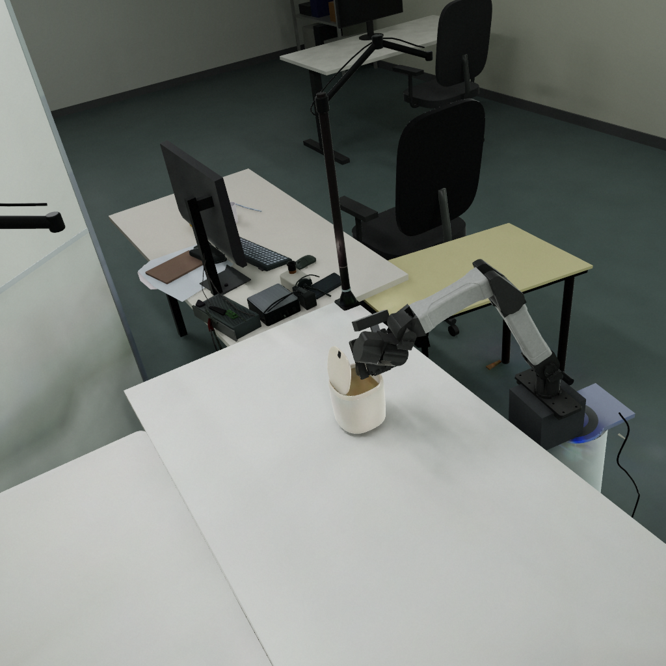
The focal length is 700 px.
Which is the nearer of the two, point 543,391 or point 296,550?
point 296,550

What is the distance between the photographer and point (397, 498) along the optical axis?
163.5cm

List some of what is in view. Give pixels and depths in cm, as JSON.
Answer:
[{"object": "stop button", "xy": [287, 282], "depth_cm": 252.3}, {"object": "monitor", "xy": [214, 224], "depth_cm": 250.5}, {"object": "notebook", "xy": [166, 272], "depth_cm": 275.2}, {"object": "power supply", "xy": [238, 327], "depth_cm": 231.1}, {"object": "cream trash bin", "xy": [367, 404], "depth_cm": 176.5}]

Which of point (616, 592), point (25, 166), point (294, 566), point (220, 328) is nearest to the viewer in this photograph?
point (616, 592)

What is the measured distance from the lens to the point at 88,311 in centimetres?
245.6

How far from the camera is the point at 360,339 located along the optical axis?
1606 mm

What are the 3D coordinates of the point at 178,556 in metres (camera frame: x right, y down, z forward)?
(-0.349, 0.505, 1.581)

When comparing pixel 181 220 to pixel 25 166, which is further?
pixel 181 220

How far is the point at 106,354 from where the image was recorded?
8.432 ft

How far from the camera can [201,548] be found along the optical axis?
159.0 cm

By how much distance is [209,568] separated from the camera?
1.543m

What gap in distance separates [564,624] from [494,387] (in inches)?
70.34

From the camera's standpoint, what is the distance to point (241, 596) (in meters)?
1.471

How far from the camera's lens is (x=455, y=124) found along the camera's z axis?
2.871 metres

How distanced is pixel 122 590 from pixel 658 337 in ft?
8.635

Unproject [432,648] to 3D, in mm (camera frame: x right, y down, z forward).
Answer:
(189, 597, 1325)

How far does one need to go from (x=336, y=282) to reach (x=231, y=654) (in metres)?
1.429

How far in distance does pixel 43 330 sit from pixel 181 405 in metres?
0.612
